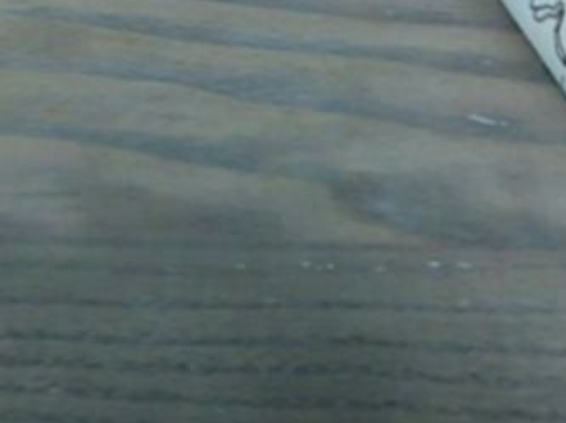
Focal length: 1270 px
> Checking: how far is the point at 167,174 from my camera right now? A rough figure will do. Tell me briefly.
Its depth is about 18 cm.
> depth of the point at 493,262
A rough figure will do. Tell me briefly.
About 17 cm from the camera.
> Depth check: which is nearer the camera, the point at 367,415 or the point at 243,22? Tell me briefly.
The point at 367,415 is nearer.
